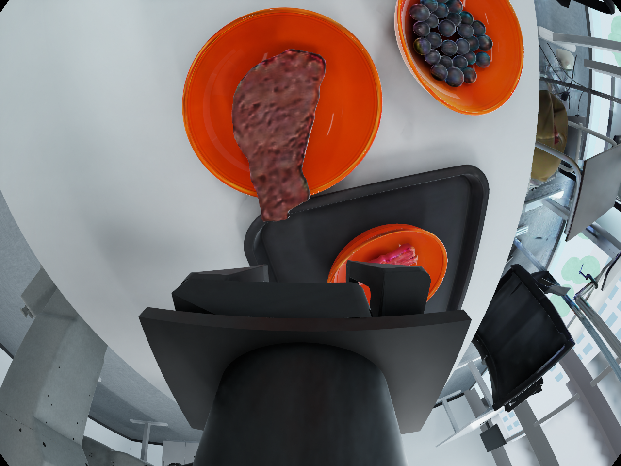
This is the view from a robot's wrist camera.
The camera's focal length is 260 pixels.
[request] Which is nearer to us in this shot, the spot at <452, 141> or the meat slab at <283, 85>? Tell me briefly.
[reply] The meat slab at <283, 85>, it seems.
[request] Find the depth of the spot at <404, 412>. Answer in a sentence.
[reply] It's about 8.0 centimetres away.
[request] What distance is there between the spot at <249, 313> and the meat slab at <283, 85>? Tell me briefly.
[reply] Looks like 17.0 centimetres.
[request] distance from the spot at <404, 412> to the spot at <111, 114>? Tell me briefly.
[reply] Best guess: 32.6 centimetres.
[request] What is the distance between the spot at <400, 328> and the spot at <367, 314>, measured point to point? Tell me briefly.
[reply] Approximately 1.1 centimetres.
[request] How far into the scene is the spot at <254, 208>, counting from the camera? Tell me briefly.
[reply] Around 27.8 centimetres.
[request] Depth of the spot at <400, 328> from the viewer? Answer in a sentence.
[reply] Its depth is about 6.6 centimetres.
